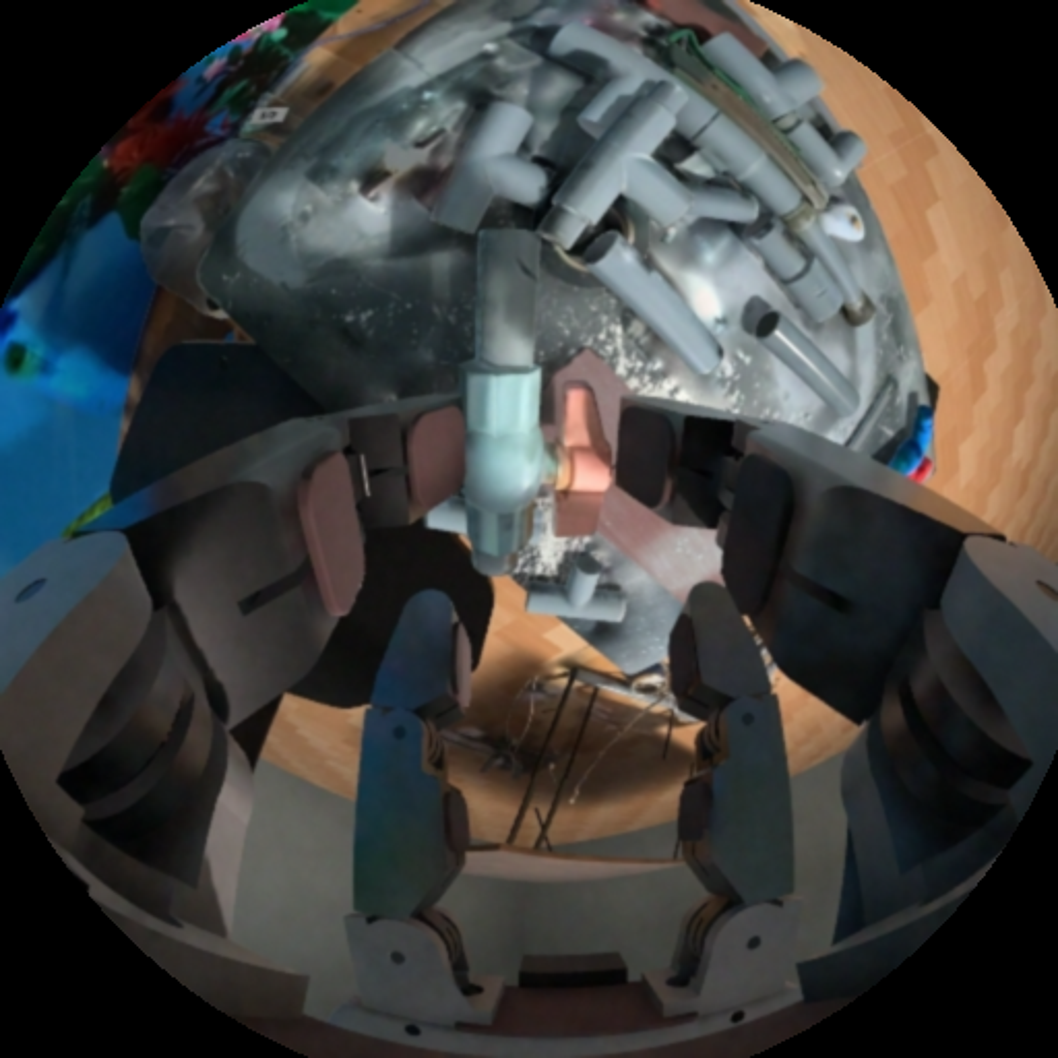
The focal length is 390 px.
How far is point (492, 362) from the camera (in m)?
0.12
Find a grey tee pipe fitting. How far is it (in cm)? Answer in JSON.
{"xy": [583, 600], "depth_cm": 31.8}
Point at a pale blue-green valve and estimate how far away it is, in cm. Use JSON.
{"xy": [499, 445], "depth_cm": 12.9}
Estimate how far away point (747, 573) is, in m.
0.07
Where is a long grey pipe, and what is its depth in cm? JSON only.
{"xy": [629, 273], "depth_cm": 15.9}
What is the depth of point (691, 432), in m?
0.10
